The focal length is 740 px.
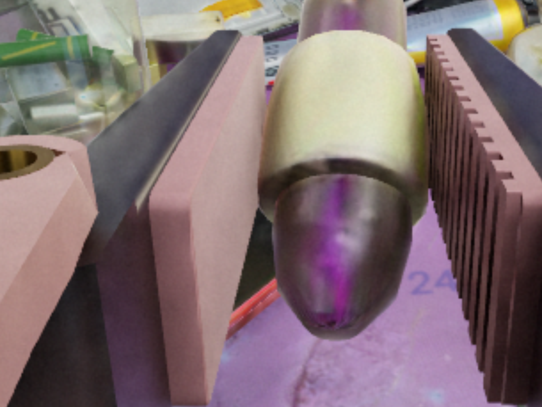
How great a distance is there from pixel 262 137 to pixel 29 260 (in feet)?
0.230

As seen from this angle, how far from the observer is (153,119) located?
6.8 cm

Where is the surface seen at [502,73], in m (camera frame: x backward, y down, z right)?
(-0.079, -0.014, 0.025)

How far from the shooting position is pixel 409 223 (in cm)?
9.3

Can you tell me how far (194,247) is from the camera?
0.056 meters

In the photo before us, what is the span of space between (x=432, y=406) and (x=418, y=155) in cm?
14.4

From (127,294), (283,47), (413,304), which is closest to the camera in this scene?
(127,294)

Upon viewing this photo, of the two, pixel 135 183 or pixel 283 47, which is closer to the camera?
pixel 135 183

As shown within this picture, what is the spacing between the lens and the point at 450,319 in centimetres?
24.5

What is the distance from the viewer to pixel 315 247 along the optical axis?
3.44 inches

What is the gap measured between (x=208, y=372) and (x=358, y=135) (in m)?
0.039

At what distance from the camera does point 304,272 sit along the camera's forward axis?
8.7cm

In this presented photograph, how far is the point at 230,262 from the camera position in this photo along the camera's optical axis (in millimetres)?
74

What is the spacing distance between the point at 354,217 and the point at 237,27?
0.346 m

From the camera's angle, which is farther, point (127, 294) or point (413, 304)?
point (413, 304)

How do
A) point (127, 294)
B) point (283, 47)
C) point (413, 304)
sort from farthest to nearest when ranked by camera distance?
point (283, 47) > point (413, 304) > point (127, 294)

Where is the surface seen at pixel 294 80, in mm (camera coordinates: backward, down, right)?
(-99, -16, 3)

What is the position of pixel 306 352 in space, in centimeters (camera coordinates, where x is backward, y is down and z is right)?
(-23.7, 4.7, 1.1)

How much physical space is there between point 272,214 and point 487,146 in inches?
1.75

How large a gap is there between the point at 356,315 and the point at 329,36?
0.128 ft

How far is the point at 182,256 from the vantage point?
5.6 centimetres

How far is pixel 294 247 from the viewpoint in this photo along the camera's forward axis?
0.089m
